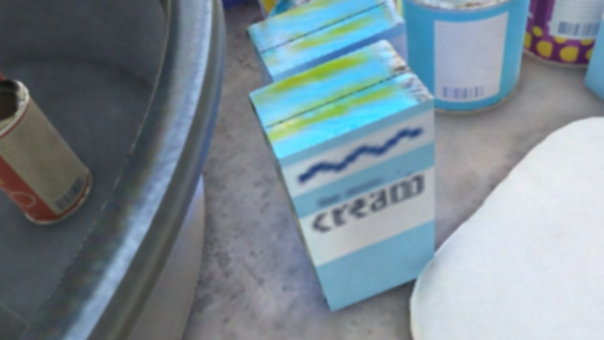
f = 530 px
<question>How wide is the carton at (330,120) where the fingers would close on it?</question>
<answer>59 millimetres</answer>
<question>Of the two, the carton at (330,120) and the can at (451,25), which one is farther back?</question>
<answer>The can</answer>
